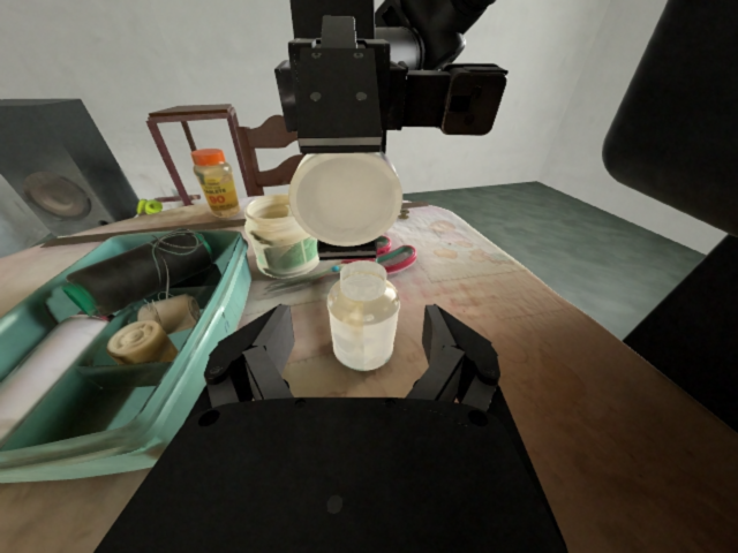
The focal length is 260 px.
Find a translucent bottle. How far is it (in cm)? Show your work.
Location: (375, 324)
Edges: (329, 315), (397, 315)
Span in the image = 397 - 329 = 68 px
Actual span ≈ 5.4 cm
Depth = focal length · actual span / span in the image = 260 · 5.4 / 68 = 20.6 cm
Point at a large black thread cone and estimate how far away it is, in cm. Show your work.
Location: (91, 282)
Edges: (107, 259), (126, 307)
Span in the image = √((126 - 107)² + (307 - 259)²) = 52 px
Actual span ≈ 4.6 cm
Depth = focal length · actual span / span in the image = 260 · 4.6 / 52 = 23.0 cm
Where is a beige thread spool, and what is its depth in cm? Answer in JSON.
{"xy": [178, 315], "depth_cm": 24.7}
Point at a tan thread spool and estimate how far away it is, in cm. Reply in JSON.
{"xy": [144, 343], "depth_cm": 20.2}
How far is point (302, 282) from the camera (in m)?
0.326
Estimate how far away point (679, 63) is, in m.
0.157
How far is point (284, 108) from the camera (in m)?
0.200
